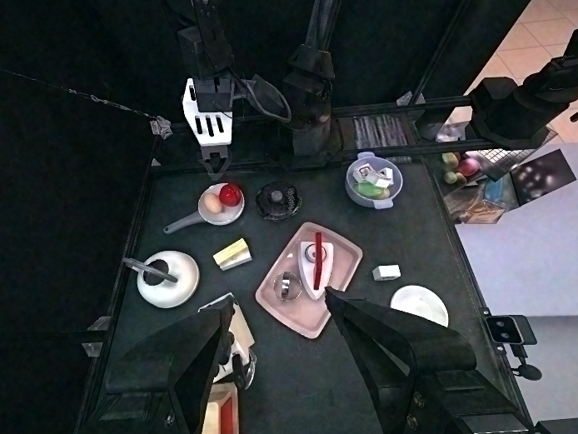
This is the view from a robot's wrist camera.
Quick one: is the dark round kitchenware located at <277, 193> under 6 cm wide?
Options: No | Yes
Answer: No
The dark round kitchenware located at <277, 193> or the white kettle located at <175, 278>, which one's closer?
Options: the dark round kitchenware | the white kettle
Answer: the white kettle
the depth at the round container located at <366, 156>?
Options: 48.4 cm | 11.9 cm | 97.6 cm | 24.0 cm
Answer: 48.4 cm
